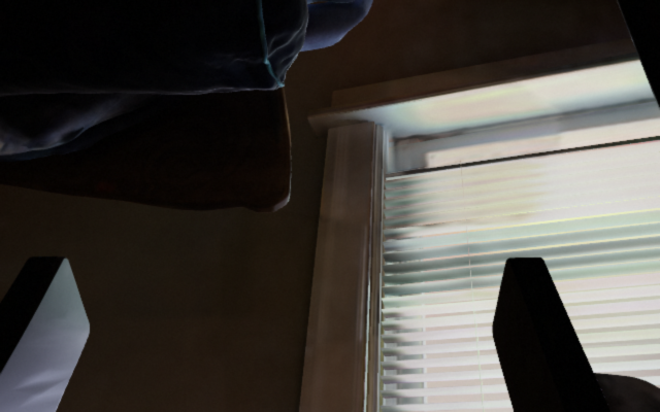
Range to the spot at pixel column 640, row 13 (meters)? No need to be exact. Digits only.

0.63

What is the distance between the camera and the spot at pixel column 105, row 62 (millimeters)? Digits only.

512

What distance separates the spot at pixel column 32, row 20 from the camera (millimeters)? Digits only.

484

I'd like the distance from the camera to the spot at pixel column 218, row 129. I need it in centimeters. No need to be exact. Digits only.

66

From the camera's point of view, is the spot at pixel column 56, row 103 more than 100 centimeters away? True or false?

False

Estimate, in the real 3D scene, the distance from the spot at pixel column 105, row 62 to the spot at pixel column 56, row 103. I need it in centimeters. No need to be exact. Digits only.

13

